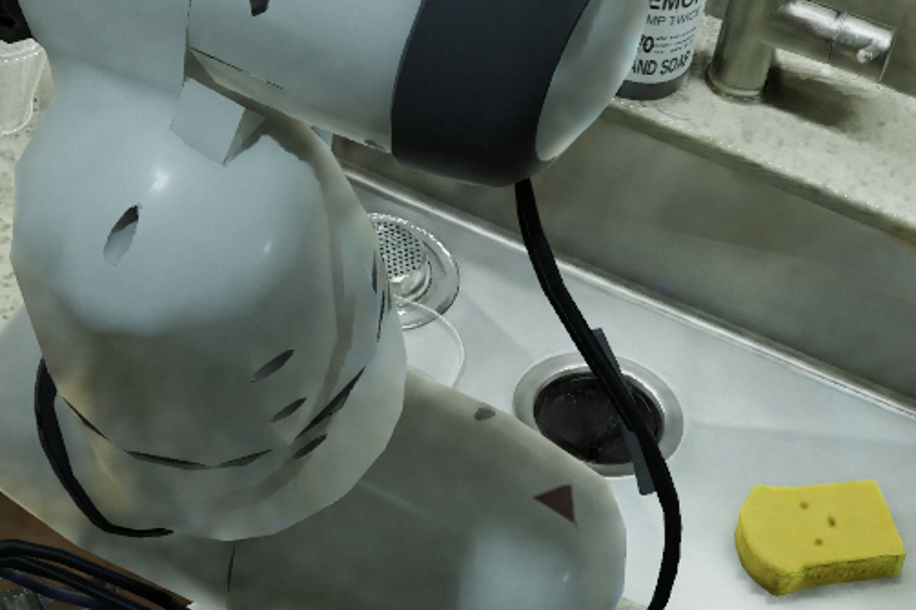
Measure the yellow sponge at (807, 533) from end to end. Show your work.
Physical size ≈ 10.6 cm
Edges: (735, 546), (892, 518)
Size in pixels = √((892 − 735)² + (546 − 518)²) = 159 px
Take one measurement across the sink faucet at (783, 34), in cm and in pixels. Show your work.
Physical size ≈ 7.7 cm
Edges: (725, 13), (832, 52)
Size in pixels = √((832 − 725)² + (52 − 13)²) = 114 px
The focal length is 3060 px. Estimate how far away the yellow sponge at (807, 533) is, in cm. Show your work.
Distance from the camera = focal length × physical size / size in pixels = 3060 × 10.6 / 159 = 204.0 cm
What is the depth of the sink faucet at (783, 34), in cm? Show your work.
Distance from the camera = focal length × physical size / size in pixels = 3060 × 7.7 / 114 = 206.7 cm
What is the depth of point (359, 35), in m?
0.83
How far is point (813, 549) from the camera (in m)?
1.96
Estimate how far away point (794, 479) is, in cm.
204.2
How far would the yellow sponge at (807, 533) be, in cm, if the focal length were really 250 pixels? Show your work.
Distance from the camera = focal length × physical size / size in pixels = 250 × 10.6 / 159 = 16.7 cm
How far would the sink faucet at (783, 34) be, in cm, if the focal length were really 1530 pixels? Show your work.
Distance from the camera = focal length × physical size / size in pixels = 1530 × 7.7 / 114 = 103.3 cm
